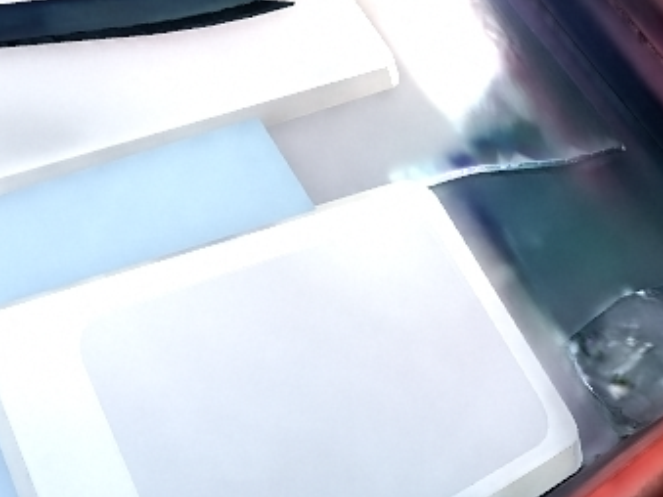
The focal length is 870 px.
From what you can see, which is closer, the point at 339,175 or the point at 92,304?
the point at 92,304

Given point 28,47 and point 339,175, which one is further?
point 339,175

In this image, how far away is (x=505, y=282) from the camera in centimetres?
28.0

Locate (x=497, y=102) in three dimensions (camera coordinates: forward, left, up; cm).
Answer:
(31.6, -5.9, 5.2)

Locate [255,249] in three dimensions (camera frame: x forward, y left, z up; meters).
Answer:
(0.228, 0.020, 0.000)

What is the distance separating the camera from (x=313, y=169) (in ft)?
0.85

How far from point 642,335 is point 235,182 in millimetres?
137

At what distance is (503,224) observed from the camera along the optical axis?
293 millimetres

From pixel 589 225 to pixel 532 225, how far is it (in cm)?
2.6

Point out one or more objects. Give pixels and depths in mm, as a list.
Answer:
- black tweezers (194, 12): 247 mm
- white rectangular slab (249, 443): 196 mm

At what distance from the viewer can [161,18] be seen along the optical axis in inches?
9.49

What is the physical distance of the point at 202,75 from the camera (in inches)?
9.75

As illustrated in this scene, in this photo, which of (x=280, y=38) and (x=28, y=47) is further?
(x=280, y=38)

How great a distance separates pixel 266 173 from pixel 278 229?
0.070 feet

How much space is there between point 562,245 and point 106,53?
0.16 metres

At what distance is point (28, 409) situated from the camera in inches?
7.13

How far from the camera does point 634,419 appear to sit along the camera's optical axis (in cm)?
26.4

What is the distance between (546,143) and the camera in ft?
1.04
